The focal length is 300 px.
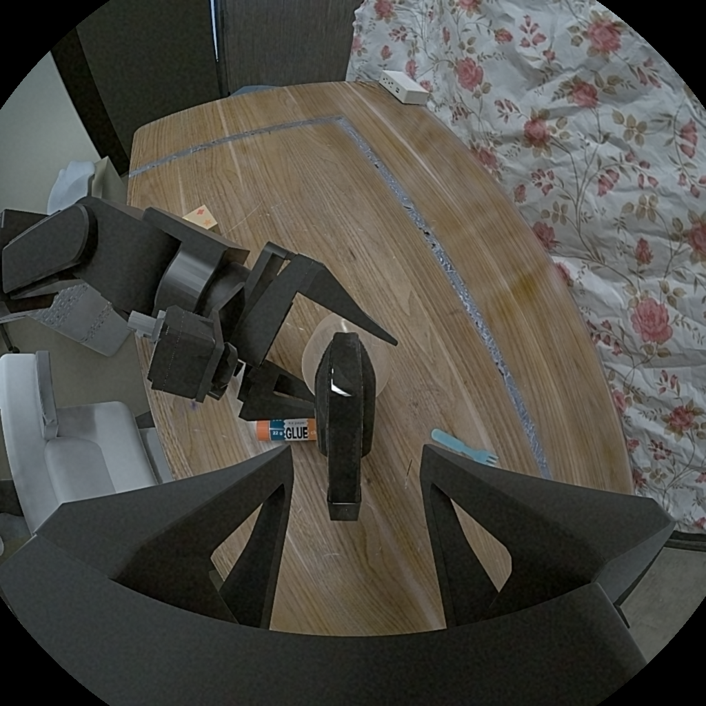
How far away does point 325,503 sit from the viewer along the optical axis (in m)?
0.316

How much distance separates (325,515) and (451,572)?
29.1cm

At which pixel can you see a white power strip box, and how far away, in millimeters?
(397, 86), 537 millimeters

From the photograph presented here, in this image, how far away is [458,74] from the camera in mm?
403

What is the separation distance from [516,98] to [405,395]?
1.895 feet

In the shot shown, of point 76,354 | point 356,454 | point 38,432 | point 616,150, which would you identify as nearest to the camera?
point 356,454

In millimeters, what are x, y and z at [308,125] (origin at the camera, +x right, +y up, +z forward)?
(-92, 474, 482)

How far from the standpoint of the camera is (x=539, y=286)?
1.505 feet

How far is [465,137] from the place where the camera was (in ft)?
1.764

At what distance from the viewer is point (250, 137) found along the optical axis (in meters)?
0.451

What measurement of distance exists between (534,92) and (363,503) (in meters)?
0.709

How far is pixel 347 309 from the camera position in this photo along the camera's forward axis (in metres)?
0.169

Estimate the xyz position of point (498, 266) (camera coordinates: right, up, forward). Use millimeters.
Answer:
(249, 149, 451)

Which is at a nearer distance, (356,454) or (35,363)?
(356,454)

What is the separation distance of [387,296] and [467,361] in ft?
0.474

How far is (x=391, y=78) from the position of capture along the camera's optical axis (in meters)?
0.534

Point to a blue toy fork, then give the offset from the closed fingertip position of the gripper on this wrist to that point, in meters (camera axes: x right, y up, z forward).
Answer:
(436, 434), offset (0.104, -0.066, 0.259)

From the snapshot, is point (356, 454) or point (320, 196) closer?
point (356, 454)

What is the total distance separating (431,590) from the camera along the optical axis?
11.80 inches
